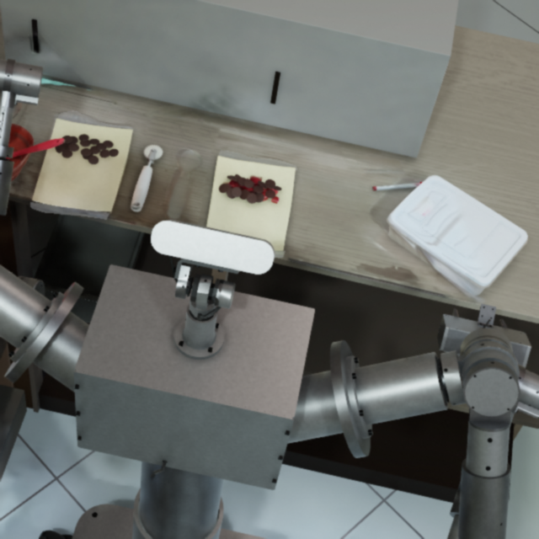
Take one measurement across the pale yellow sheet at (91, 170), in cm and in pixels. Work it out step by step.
Physical span ≈ 16.5 cm
Opposite edges: (44, 157), (120, 179)
Span in pixels = √((120 − 44)² + (179 − 157)²) = 79 px
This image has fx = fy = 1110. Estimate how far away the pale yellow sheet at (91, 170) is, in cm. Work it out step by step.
Depth = focal length × physical span ÷ span in pixels = 1110 × 16.5 ÷ 79 = 231.8 cm
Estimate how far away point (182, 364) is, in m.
1.468
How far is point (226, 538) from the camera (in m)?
2.503
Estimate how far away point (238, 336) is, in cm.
150.4
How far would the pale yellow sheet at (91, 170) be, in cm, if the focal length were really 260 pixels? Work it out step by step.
Depth = focal length × physical span ÷ span in pixels = 260 × 16.5 ÷ 79 = 54.3 cm
